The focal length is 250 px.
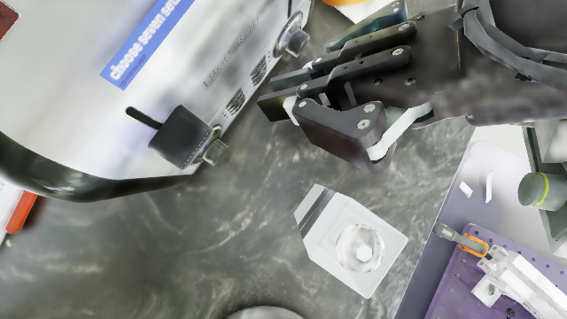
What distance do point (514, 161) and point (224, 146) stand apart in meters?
0.48

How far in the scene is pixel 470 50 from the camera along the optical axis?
0.10 m

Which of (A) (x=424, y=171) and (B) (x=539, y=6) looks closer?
(B) (x=539, y=6)

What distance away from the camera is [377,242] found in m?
0.16

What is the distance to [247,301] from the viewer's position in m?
0.30

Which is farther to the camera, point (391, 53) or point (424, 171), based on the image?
point (424, 171)

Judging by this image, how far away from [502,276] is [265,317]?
13.73 inches

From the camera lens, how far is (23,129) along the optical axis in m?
0.12

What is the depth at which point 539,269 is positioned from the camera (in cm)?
41.3

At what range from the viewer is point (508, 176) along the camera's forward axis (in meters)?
0.43

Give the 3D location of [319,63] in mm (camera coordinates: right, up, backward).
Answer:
(25, 66, -174)

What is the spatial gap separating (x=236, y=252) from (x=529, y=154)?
28.2cm

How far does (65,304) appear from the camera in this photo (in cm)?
29.6

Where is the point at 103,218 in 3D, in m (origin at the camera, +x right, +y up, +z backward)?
(-0.213, -0.070, -0.301)

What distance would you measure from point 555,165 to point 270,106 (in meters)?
0.17

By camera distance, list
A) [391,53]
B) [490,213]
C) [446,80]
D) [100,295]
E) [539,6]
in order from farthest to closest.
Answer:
1. [490,213]
2. [100,295]
3. [391,53]
4. [446,80]
5. [539,6]

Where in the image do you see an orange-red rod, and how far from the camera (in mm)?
[21,210], 287 mm

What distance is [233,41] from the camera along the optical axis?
169mm
